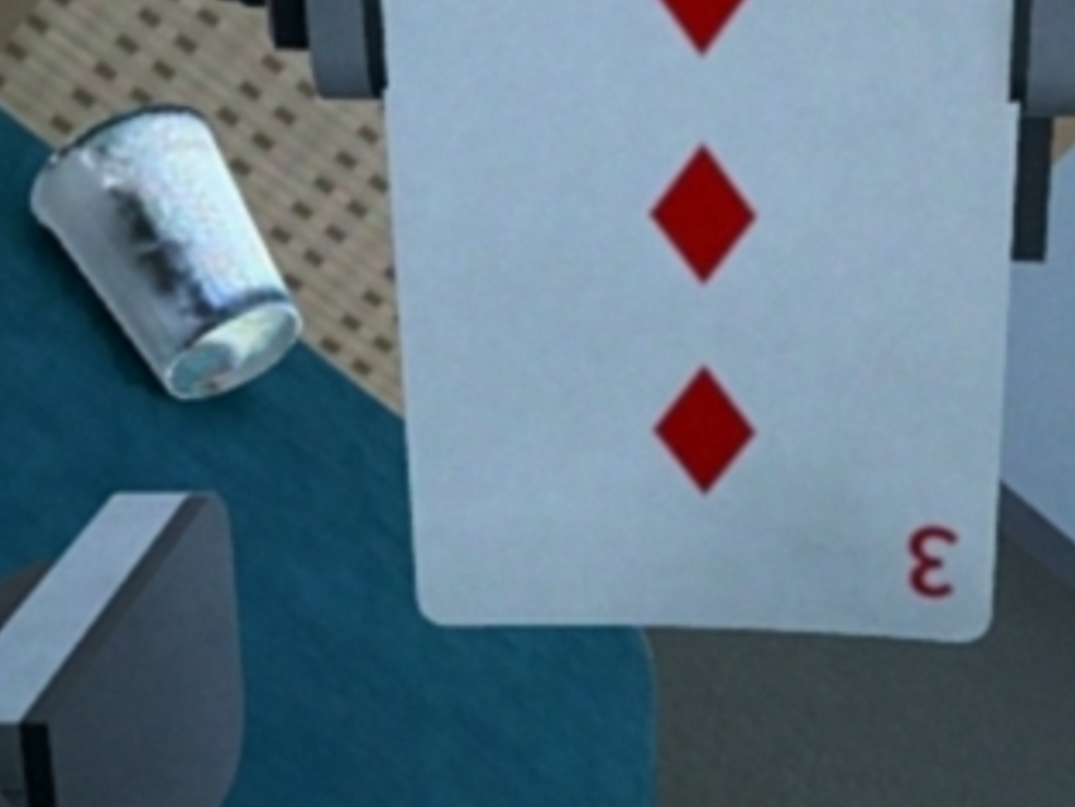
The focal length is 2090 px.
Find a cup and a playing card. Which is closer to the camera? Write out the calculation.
Cup: at (115, 183), depth ≈ 77.3 cm
Playing card: at (771, 348), depth ≈ 19.8 cm
Compare the depths: 19.8 < 77.3
Answer: playing card
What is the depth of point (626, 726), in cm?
85.5
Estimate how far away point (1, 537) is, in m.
0.645
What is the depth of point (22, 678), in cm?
11.7
